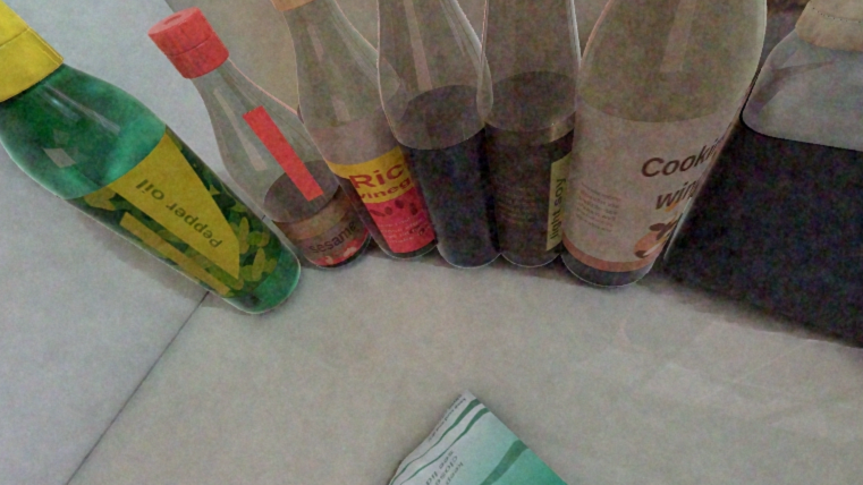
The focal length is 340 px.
(1) Looking at the picture, what's the actual width of the green bottle located at x=57, y=139? Report lengths in metres.
Solution: 0.072 m
(2) Is it the bottle located at x=668, y=69 or the dark sauce bottle located at x=445, y=47 that's closer to the camera?
Solution: The bottle
(3) what is distance between the bottle located at x=668, y=69 and the dark sauce bottle located at x=445, y=47
Report lengths in metres.
Solution: 0.088 m
